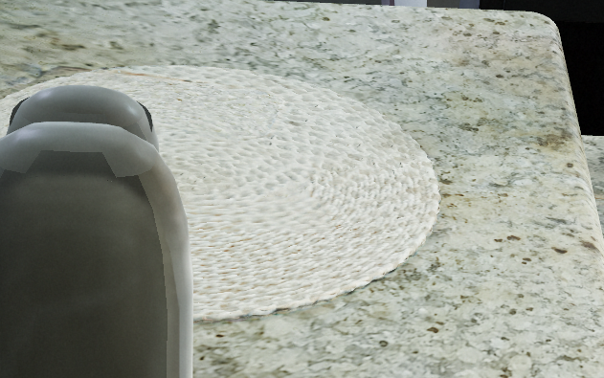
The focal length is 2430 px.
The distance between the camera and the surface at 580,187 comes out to 181cm.
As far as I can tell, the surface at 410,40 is 202cm from the camera.
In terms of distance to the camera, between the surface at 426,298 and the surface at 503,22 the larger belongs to the surface at 503,22.
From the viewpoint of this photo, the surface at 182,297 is 83cm away.
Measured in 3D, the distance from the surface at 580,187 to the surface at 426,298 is 21cm.
